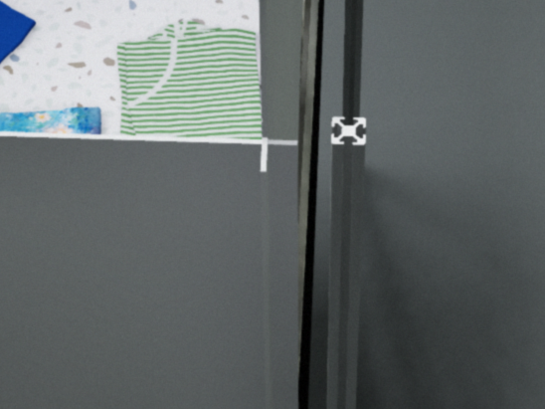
Question: How far does pixel (173,131) lie from the point of view of this shot? Use m.
Answer: 3.18 m.

Question: depth from camera for pixel (19,305)
Use m.
Answer: 2.25 m.

Question: How far is pixel (293,335) from me, looking through this camera? Use m.
Answer: 2.28 m.

Question: How far into the scene is pixel (331,228), counting from the camera? Use m.
Answer: 2.11 m.

Question: Let me check the distance from pixel (173,131) to pixel (19,305). Use m.
Answer: 0.96 m.

Question: If I'm looking through this camera, how far away is pixel (148,211)? Use m.
Answer: 2.11 m.

Question: What's the depth of pixel (85,387) in this frame? Use m.
Answer: 2.38 m.

